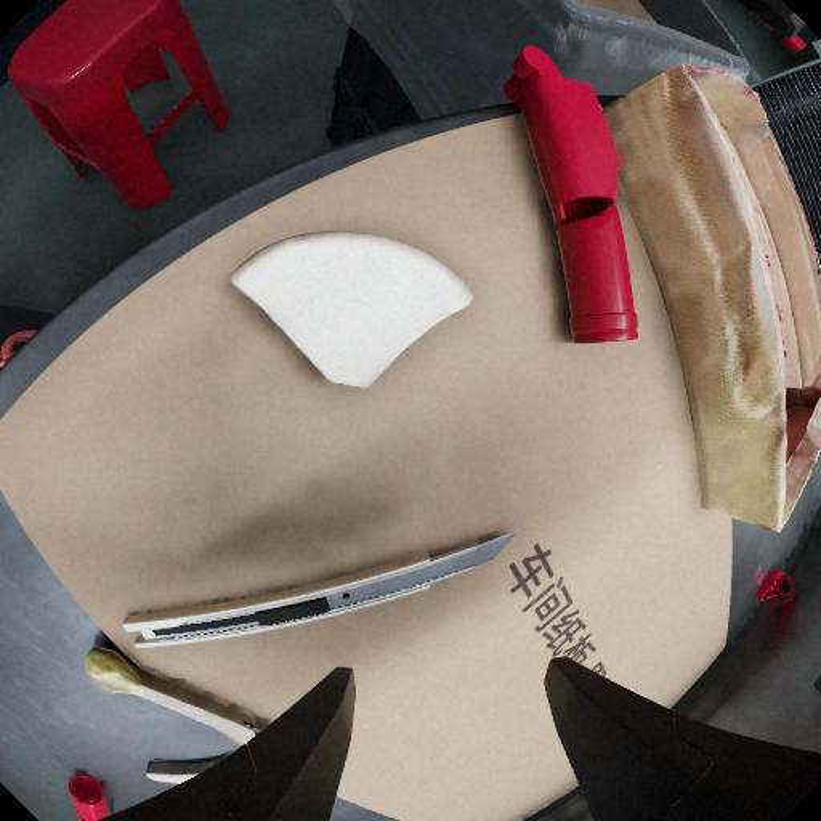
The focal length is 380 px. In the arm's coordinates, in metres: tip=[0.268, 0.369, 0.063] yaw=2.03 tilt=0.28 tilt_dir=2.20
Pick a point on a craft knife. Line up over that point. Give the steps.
Craft knife: pixel (428, 573)
Going straight down, the gripper lands at: (399, 573)
Error right in the picture ~ 0.011 m
Error up in the picture ~ -0.002 m
Picture right, in the arm's axes = (cos(yaw), sin(yaw)) = (cos(2.03), sin(2.03)) = (-0.443, 0.896)
Picture up, in the arm's axes = (-sin(yaw), cos(yaw)) = (-0.896, -0.443)
Move = error right * picture right + error up * picture up = 0.011 * (-0.443, 0.896) + (-0.002) * (-0.896, -0.443) = (-0.003, 0.011) m
Goal = tip + move = (0.268, 0.369) + (-0.003, 0.011) = (0.265, 0.380) m
Distance to move = sqrt((-0.003)**2 + 0.011**2) = 0.011 m
Already lined up (within 0.02 m)? 0.011 < 0.02, so yes
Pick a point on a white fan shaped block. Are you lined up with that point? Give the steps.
White fan shaped block: pixel (335, 310)
Going straight down, the gripper lands at: (399, 573)
Error right in the picture ~ -0.020 m
Error up in the picture ~ 0.088 m
Picture right, in the arm's axes = (cos(yaw), sin(yaw)) = (cos(2.03), sin(2.03)) = (-0.443, 0.896)
Picture up, in the arm's axes = (-sin(yaw), cos(yaw)) = (-0.896, -0.443)
Move = error right * picture right + error up * picture up = -0.020 * (-0.443, 0.896) + 0.088 * (-0.896, -0.443) = (-0.070, -0.057) m
Goal = tip + move = (0.268, 0.369) + (-0.070, -0.057) = (0.198, 0.312) m
Distance to move = sqrt((-0.070)**2 + (-0.057)**2) = 0.090 m
Lined up (within 0.02 m)? 0.090 >= 0.02, so no
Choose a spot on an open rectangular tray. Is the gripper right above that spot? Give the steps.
Open rectangular tray: pixel (698, 149)
Going straight down, the gripper lands at: (399, 573)
Error right in the picture ~ 0.109 m
Error up in the picture ~ 0.162 m
Picture right, in the arm's axes = (cos(yaw), sin(yaw)) = (cos(2.03), sin(2.03)) = (-0.443, 0.896)
Picture up, in the arm's axes = (-sin(yaw), cos(yaw)) = (-0.896, -0.443)
Move = error right * picture right + error up * picture up = 0.109 * (-0.443, 0.896) + 0.162 * (-0.896, -0.443) = (-0.193, 0.026) m
Goal = tip + move = (0.268, 0.369) + (-0.193, 0.026) = (0.075, 0.395) m
Distance to move = sqrt((-0.193)**2 + 0.026**2) = 0.195 m
Lined up (within 0.02 m)? 0.195 >= 0.02, so no
